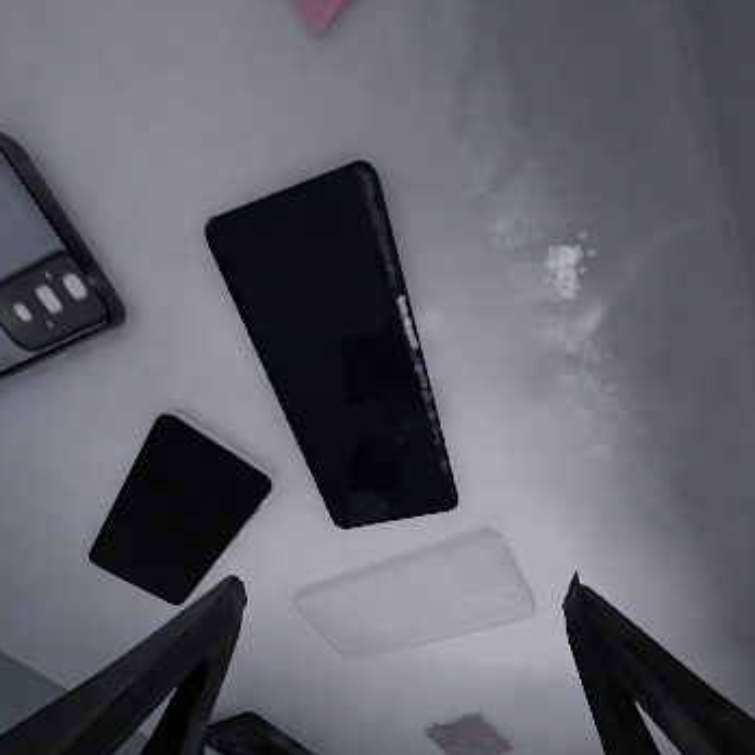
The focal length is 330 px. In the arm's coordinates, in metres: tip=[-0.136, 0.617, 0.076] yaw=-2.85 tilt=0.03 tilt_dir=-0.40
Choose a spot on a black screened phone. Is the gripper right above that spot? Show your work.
Black screened phone: at (213, 487)
Going straight down, the gripper lands at: (410, 455)
Offset right in the image ≈ -0.110 m
Offset up in the image ≈ -0.026 m
Image right, in the arm's axes = (cos(yaw), sin(yaw)) = (cos(-2.85), sin(-2.85)) = (-0.958, -0.287)
Image up, in the arm's axes = (-sin(yaw), cos(yaw)) = (0.287, -0.958)
Move = offset right × image right + offset up × image up = -0.110 × (-0.958, -0.287) + (-0.026) × (0.287, -0.958) = (0.098, 0.056) m
Goal = tip + move = (-0.136, 0.617) + (0.098, 0.056) = (-0.038, 0.673) m
Length of the move = √(0.098² + 0.056²) = 0.113 m
Lined up (within 0.02 m)? 0.113 ≥ 0.02, so no
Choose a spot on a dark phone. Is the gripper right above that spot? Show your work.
Dark phone: at (324, 278)
Going straight down, the gripper lands at: (410, 455)
Offset right in the image ≈ -0.038 m
Offset up in the image ≈ 0.082 m
Image right, in the arm's axes = (cos(yaw), sin(yaw)) = (cos(-2.85), sin(-2.85)) = (-0.958, -0.287)
Image up, in the arm's axes = (-sin(yaw), cos(yaw)) = (0.287, -0.958)
Move = offset right × image right + offset up × image up = -0.038 × (-0.958, -0.287) + 0.082 × (0.287, -0.958) = (0.060, -0.068) m
Goal = tip + move = (-0.136, 0.617) + (0.060, -0.068) = (-0.076, 0.549) m
Length of the move = √(0.060² + (-0.068)²) = 0.091 m
Lined up (within 0.02 m)? 0.091 ≥ 0.02, so no
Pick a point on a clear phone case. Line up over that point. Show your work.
Clear phone case: at (478, 578)
Going straight down, the gripper lands at: (410, 455)
Offset right in the image ≈ 0.047 m
Offset up in the image ≈ -0.091 m
Image right, in the arm's axes = (cos(yaw), sin(yaw)) = (cos(-2.85), sin(-2.85)) = (-0.958, -0.287)
Image up, in the arm's axes = (-sin(yaw), cos(yaw)) = (0.287, -0.958)
Move = offset right × image right + offset up × image up = 0.047 × (-0.958, -0.287) + (-0.091) × (0.287, -0.958) = (-0.071, 0.074) m
Goal = tip + move = (-0.136, 0.617) + (-0.071, 0.074) = (-0.207, 0.691) m
Length of the move = √((-0.071)² + 0.074²) = 0.103 m
Already lined up (within 0.02 m)? 0.103 ≥ 0.02, so no
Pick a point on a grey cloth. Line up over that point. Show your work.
Grey cloth: at (478, 743)
Going straight down, the gripper lands at: (410, 455)
Offset right in the image ≈ 0.070 m
Offset up in the image ≈ -0.292 m
Image right, in the arm's axes = (cos(yaw), sin(yaw)) = (cos(-2.85), sin(-2.85)) = (-0.958, -0.287)
Image up, in the arm's axes = (-sin(yaw), cos(yaw)) = (0.287, -0.958)
Move = offset right × image right + offset up × image up = 0.070 × (-0.958, -0.287) + (-0.292) × (0.287, -0.958) = (-0.151, 0.260) m
Goal = tip + move = (-0.136, 0.617) + (-0.151, 0.260) = (-0.287, 0.877) m
Length of the move = √((-0.151)² + 0.260²) = 0.301 m
Already lined up (within 0.02 m)? 0.301 ≥ 0.02, so no
